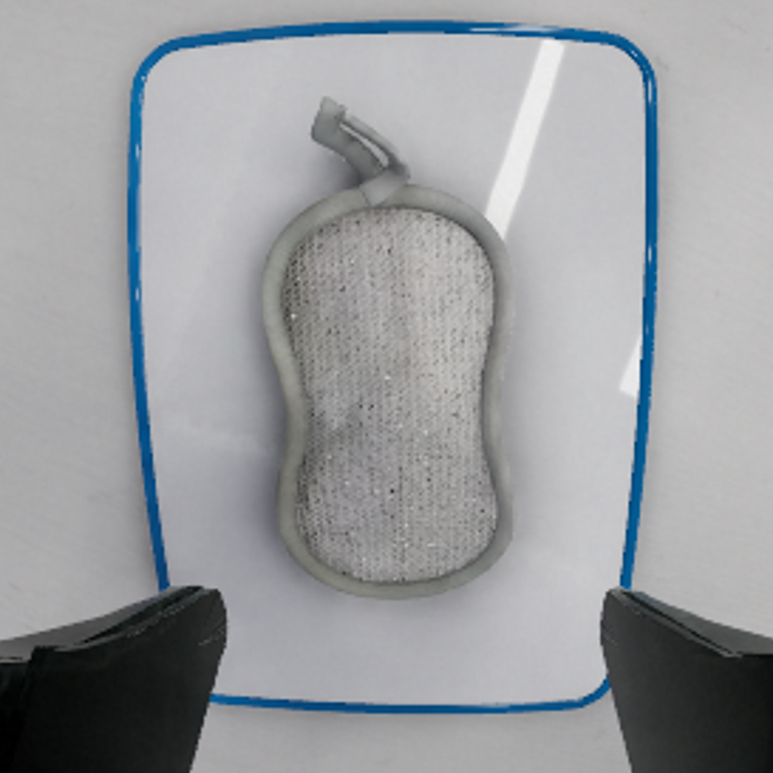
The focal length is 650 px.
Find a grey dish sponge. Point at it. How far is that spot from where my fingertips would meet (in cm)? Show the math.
Where the fingertips would meet: pixel (410, 564), depth ≈ 13.2 cm
Grey dish sponge: pixel (417, 426), depth ≈ 23.8 cm
Forward = object depth - fingertip depth = 23.8 - 13.2 = 10.6 cm
Right of the fingertips ≈ 0.0 cm
Down from the fingertips ≈ -2.8 cm
Distance = √(forward² + right² + down²) = √(10.6² + 0.0² + (-2.8)²) = 11.0 cm
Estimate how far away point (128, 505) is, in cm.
26.9
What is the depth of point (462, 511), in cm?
24.6
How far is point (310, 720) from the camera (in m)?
0.295
